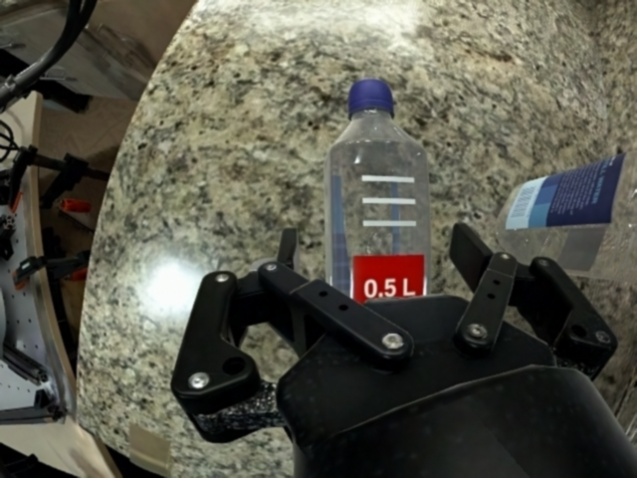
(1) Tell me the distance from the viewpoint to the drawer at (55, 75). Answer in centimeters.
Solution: 73.4
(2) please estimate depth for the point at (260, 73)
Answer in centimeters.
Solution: 21.6
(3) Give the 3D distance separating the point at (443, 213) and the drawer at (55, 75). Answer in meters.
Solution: 1.409
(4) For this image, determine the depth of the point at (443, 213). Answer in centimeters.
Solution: 21.5
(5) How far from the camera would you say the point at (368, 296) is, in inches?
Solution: 6.1
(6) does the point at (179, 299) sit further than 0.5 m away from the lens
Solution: no
